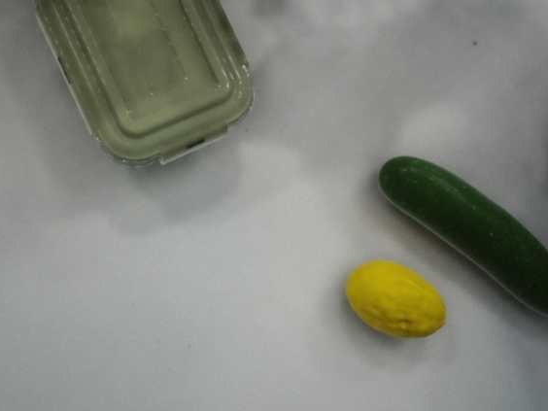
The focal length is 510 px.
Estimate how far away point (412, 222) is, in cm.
37.8
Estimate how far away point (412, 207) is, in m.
0.349
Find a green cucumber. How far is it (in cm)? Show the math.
Pixel: (436, 199)
Edge pixels: (465, 255), (501, 207)
Span in pixels = √((501 - 465)² + (255 - 207)²) = 60 px
Actual span ≈ 4.1 cm
Distance from the camera = focal length · actual span / span in pixels = 510 · 4.1 / 60 = 34.9 cm
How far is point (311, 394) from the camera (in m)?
0.358
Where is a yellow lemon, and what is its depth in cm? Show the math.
Pixel: (373, 300)
Edge pixels: (348, 277), (443, 324)
Span in pixels = √((443 - 348)² + (324 - 277)²) = 106 px
Actual span ≈ 6.7 cm
Distance from the camera = focal length · actual span / span in pixels = 510 · 6.7 / 106 = 32.2 cm
